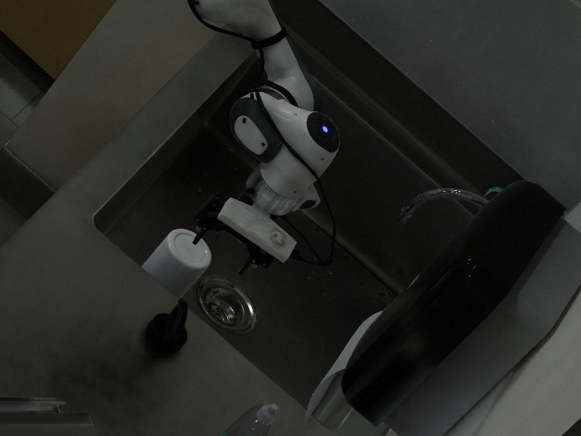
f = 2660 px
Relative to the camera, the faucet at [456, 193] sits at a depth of 15.4 feet.
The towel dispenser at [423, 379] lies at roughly 13.7 feet from the camera.
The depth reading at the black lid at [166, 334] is 14.6 feet.
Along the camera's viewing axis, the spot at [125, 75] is 17.9 feet out.
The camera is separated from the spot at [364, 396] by 13.9 feet.
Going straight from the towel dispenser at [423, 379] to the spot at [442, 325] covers 0.4 feet.
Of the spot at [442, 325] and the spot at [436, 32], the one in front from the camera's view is the spot at [442, 325].
